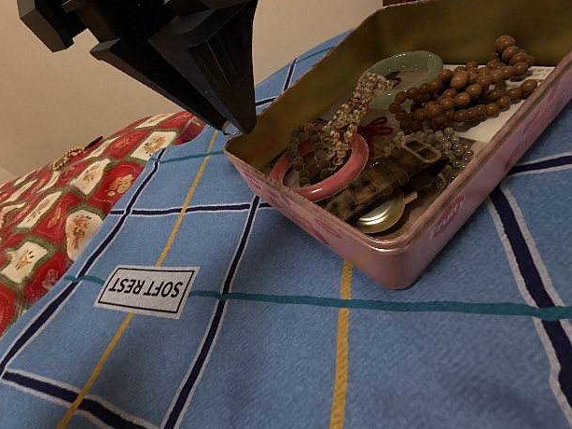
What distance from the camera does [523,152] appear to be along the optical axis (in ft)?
0.50

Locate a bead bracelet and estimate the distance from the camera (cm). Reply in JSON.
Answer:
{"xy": [314, 136], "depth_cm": 19.3}

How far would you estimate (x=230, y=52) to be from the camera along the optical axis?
4.75 inches

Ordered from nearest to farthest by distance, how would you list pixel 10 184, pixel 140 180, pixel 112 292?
1. pixel 112 292
2. pixel 140 180
3. pixel 10 184

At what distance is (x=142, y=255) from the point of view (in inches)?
8.92

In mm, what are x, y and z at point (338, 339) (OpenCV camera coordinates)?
(26, 64, 128)

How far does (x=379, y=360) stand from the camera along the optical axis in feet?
0.38

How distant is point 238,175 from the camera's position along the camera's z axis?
251 millimetres

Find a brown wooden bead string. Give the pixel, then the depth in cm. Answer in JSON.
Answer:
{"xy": [466, 101], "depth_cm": 16.4}

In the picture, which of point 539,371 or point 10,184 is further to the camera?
point 10,184

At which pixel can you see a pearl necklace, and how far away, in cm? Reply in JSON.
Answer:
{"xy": [355, 103], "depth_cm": 20.6}

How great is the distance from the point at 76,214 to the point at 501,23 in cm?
48.5

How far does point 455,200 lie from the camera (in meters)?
0.12

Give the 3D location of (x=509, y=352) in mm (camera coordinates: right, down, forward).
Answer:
(87, 55, 103)

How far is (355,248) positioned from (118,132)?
0.61m

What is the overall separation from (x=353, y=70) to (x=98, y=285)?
311mm

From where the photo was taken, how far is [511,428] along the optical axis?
90 mm

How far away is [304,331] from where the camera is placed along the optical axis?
0.14 m

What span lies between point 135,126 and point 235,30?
20.39 inches

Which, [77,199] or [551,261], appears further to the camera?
[77,199]

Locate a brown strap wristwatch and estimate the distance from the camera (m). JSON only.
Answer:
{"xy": [373, 190], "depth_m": 0.140}
